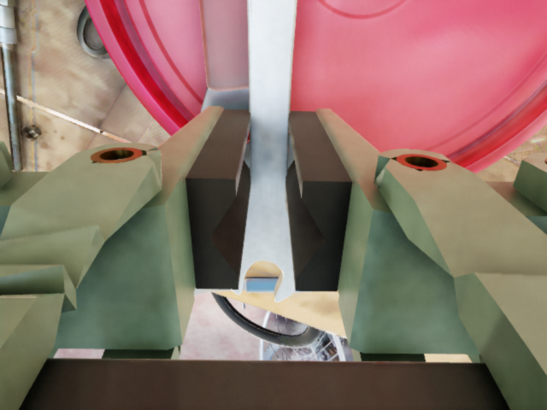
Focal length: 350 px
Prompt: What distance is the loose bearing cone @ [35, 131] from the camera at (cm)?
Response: 32.8 centimetres

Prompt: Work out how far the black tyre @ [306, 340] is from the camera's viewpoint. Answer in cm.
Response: 124.3 centimetres

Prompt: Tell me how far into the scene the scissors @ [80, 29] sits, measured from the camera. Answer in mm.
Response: 295 millimetres

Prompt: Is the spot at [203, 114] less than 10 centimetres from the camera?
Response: yes

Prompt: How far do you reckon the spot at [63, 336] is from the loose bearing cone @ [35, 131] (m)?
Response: 0.349 metres

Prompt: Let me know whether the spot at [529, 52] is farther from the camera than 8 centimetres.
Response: yes

